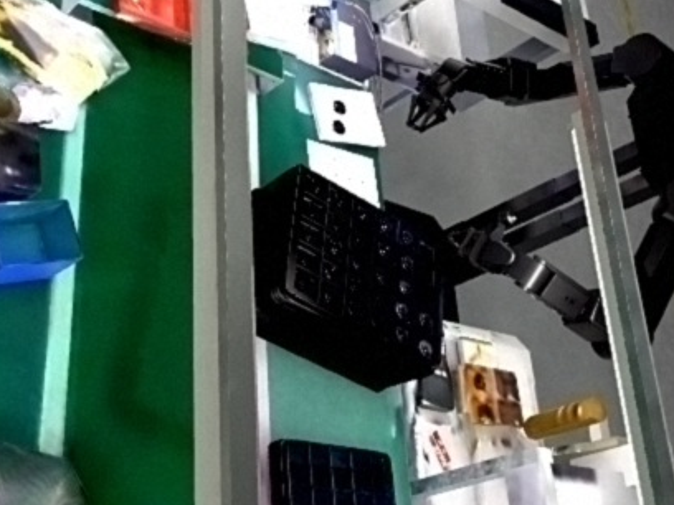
<question>Is it the blue parts bin at (48, 251) or the black compartment tray at (425, 259) that's closer to the camera? Tell me briefly.</question>
<answer>Should be the blue parts bin.</answer>
<question>What distance is the spot at (469, 60) from the camera at? Tell me briefly.</question>
<answer>Its depth is about 285 centimeters.</answer>
<question>What's the camera-distance offset of the spot at (668, 116) beyond the spot at (202, 459)? Tell me briefly.</question>
<answer>About 130 centimeters.</answer>
<question>Tell me the distance from the viewpoint to the spot at (63, 441). Tell me briefly.</question>
<answer>Looks like 209 centimeters.</answer>
<question>what is distance of the spot at (233, 264) to the camera
Tell me briefly.</question>
<answer>Maybe 142 centimeters.</answer>
